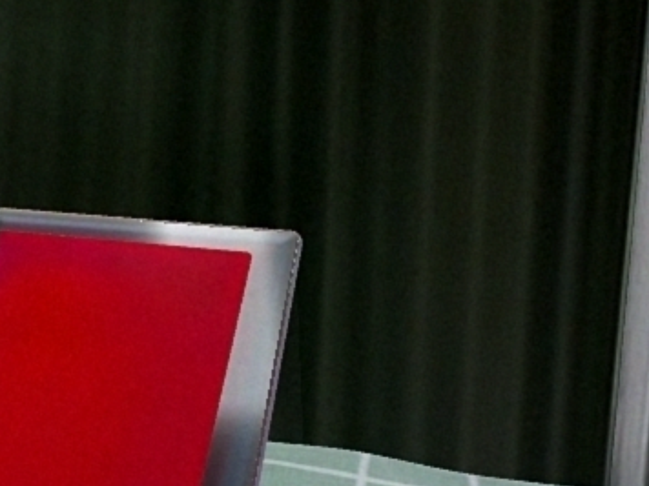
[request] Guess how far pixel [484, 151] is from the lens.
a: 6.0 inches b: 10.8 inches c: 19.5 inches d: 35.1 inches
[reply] c
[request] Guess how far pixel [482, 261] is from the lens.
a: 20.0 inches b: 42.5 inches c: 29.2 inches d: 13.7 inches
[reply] a
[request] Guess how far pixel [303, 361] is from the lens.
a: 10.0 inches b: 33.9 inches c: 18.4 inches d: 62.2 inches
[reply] c
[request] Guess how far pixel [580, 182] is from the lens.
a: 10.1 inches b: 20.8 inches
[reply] b
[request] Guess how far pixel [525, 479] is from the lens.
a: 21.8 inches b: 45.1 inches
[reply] a
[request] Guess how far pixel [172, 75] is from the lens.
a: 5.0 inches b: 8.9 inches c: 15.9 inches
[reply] c
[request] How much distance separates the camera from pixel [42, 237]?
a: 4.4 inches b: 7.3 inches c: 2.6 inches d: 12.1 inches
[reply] b
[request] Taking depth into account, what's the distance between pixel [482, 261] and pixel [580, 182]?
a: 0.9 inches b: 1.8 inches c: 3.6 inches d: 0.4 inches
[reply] c
